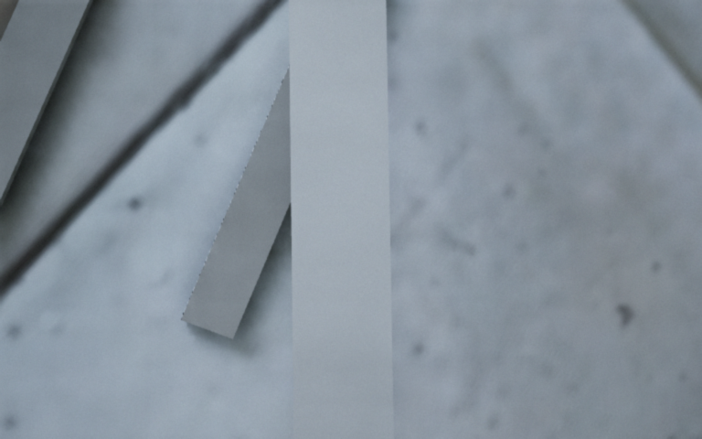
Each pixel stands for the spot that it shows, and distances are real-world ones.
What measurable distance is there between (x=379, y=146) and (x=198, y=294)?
0.071 meters

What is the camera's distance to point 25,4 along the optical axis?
0.123 m

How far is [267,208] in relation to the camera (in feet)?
0.443

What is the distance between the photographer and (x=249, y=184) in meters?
0.134

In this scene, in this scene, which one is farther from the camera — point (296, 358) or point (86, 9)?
point (86, 9)

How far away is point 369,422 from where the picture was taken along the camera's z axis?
74 mm

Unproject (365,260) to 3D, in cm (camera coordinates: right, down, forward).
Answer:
(0.2, 0.5, 7.5)

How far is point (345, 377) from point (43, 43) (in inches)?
3.68

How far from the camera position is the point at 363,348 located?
0.075m

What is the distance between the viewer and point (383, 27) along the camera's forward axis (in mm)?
76

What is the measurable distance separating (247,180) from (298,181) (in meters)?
0.061

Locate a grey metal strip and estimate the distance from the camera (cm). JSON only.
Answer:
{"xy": [343, 225], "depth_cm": 7.5}

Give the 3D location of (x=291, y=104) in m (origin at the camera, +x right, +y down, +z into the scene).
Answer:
(-0.007, -0.014, 0.076)

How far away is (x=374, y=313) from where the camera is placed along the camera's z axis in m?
0.075

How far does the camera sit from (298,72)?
0.076 metres

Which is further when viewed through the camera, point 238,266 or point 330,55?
point 238,266
